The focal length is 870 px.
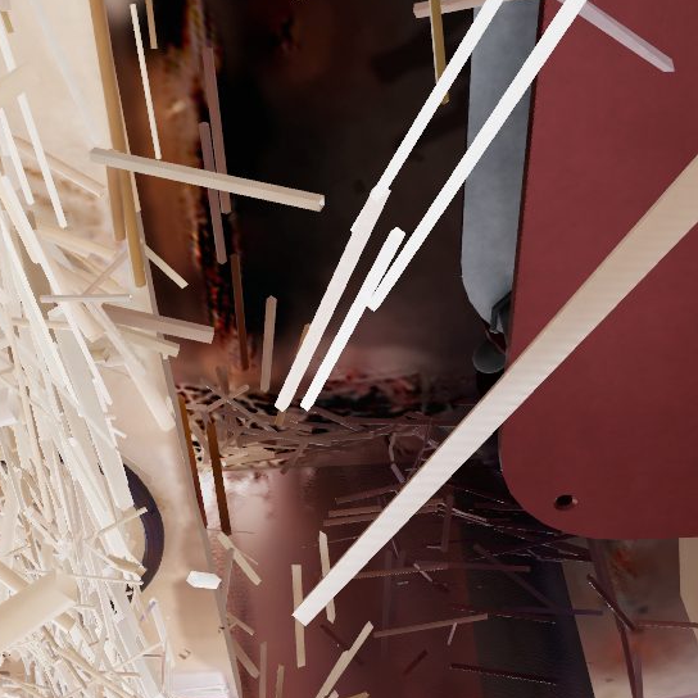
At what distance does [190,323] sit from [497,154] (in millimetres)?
385

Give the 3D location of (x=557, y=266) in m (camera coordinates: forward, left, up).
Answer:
(0.373, -0.090, 0.036)

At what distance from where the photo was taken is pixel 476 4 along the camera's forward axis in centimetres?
19.1

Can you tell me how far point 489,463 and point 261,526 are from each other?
247mm

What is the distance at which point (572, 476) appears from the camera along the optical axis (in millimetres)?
454

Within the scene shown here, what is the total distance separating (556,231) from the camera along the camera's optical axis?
36.2 cm

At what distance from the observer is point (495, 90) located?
511 millimetres

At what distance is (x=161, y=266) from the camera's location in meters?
0.191

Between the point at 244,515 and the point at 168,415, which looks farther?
the point at 244,515

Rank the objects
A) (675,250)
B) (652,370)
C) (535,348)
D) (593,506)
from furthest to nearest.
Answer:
(593,506) > (652,370) > (675,250) > (535,348)

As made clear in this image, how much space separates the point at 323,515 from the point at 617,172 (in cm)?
59.0

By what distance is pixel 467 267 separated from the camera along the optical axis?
587 mm

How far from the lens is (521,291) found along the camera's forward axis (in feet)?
1.250

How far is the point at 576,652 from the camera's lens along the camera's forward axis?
2.402ft

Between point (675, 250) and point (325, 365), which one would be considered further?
point (675, 250)

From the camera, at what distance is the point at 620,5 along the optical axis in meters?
0.306

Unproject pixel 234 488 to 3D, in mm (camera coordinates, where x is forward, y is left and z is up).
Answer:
(905, 120, -145)

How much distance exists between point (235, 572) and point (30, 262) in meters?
0.702

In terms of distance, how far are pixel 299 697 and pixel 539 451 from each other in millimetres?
386

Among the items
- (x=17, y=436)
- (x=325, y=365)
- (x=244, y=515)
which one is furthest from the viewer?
(x=244, y=515)

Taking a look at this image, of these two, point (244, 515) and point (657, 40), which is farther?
point (244, 515)

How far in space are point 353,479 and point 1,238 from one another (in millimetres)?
807

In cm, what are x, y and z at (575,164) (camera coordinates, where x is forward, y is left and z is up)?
(34.4, -9.0, 7.3)
